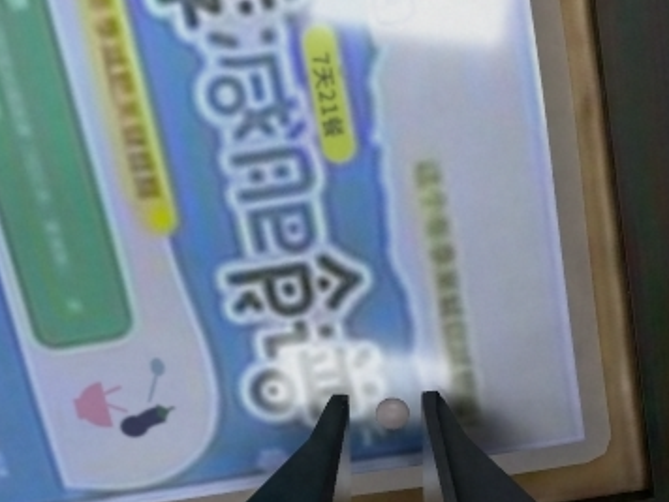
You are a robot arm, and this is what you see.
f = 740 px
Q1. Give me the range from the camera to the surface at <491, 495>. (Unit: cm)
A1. 15.8 centimetres.

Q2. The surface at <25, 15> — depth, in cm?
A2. 19.9 centimetres.

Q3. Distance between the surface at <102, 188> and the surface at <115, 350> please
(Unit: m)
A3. 0.047 metres.

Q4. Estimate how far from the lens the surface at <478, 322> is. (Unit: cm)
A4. 21.1 centimetres.

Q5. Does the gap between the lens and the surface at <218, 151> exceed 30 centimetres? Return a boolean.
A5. False

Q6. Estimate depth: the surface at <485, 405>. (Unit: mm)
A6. 217 millimetres.

